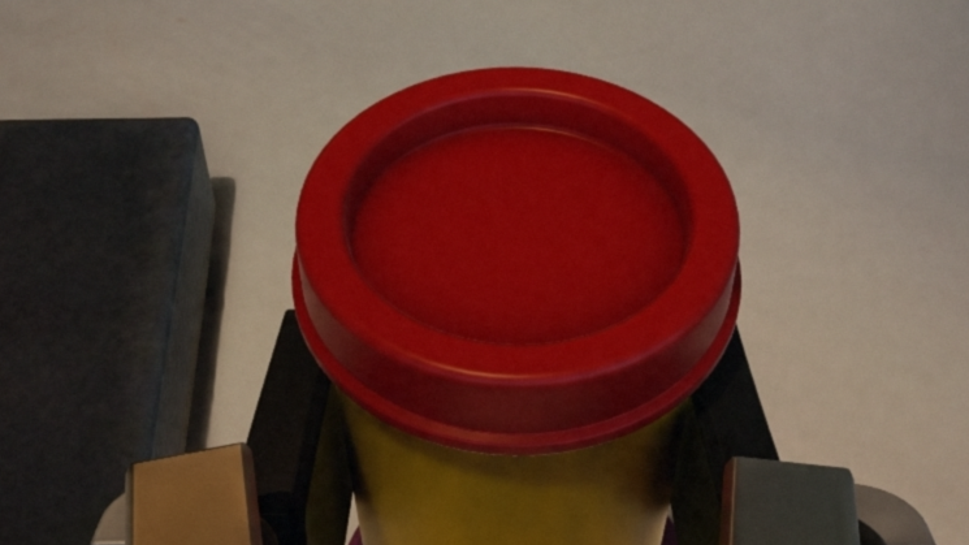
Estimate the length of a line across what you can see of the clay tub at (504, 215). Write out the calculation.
Physical size ≈ 4.1 cm
Edge pixels: (298, 320), (735, 320)
Size in the image = 735 - 298 = 437 px
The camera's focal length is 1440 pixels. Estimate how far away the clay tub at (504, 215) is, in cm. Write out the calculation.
Depth = focal length × physical size / size in the image = 1440 × 4.1 / 437 = 13.5 cm
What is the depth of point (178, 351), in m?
0.265
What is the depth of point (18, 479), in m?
0.232
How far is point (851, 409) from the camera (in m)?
0.278
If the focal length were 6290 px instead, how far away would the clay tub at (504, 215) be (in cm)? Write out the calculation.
Depth = focal length × physical size / size in the image = 6290 × 4.1 / 437 = 59.0 cm
